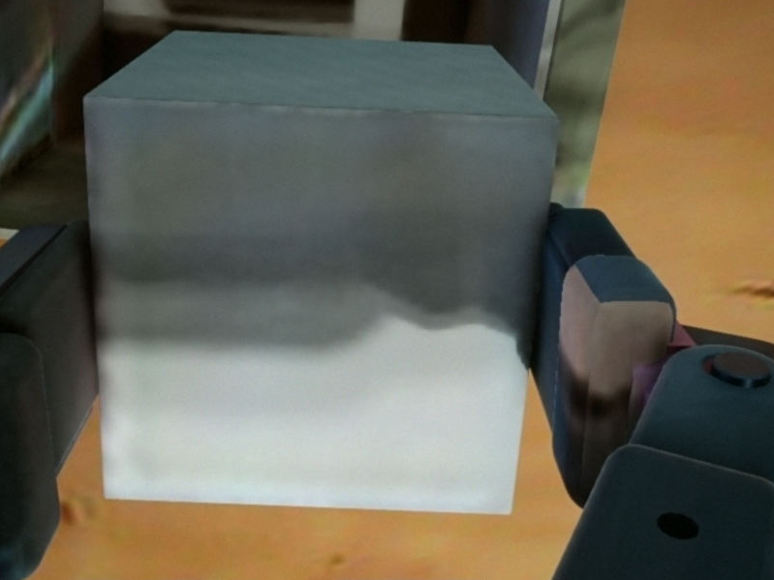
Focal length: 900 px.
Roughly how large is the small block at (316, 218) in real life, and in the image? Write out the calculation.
Physical span ≈ 7.4 cm
Endpoints: (305, 506), (324, 37)
Apparent span = √((324 − 305)² + (506 − 37)²) = 469 px
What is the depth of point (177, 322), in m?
0.120
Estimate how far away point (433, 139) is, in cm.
11.1
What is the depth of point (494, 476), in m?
0.128
